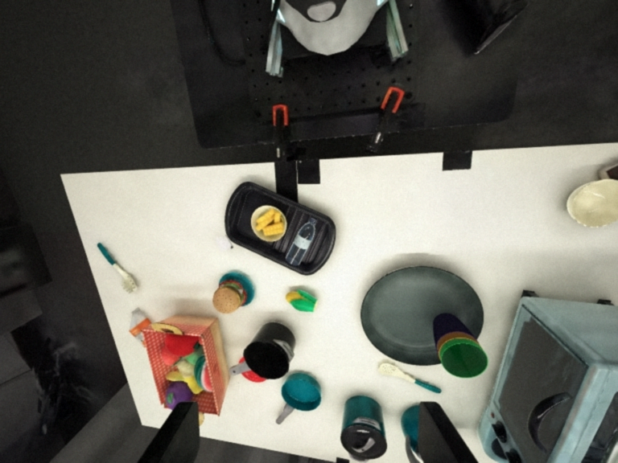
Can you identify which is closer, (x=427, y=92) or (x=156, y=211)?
(x=427, y=92)

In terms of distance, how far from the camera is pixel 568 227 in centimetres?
47.4

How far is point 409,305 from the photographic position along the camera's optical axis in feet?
1.893

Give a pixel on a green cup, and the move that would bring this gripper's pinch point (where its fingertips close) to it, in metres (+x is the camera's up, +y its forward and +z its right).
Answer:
(462, 358), offset (-0.184, 0.397, 0.311)

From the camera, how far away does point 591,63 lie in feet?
3.216

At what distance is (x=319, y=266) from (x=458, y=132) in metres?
1.011

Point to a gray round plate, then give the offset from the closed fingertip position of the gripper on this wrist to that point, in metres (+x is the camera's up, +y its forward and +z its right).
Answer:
(408,337), offset (-0.180, 0.489, 0.239)

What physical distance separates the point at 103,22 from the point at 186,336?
5.558 feet

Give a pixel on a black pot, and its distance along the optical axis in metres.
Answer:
(265, 353), 0.684 metres

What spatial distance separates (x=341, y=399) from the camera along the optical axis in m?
0.705

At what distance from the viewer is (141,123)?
142.6 centimetres

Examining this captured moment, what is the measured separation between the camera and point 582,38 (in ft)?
3.165

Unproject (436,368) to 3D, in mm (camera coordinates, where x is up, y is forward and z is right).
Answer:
(-338, 617, 314)

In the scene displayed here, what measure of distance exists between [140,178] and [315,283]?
51.0 centimetres

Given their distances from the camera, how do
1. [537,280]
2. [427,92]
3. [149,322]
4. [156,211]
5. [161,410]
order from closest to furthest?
[427,92] < [537,280] < [156,211] < [149,322] < [161,410]

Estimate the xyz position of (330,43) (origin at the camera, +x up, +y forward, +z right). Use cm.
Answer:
(29.1, 38.6, 3.3)

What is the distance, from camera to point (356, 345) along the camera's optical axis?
2.111ft

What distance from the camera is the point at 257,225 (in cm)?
57.4

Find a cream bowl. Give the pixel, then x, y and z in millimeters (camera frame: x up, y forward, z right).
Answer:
[589, 209], at (40, 455, 510)

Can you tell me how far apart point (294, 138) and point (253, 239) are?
10.01 inches

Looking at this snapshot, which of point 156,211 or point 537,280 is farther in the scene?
point 156,211
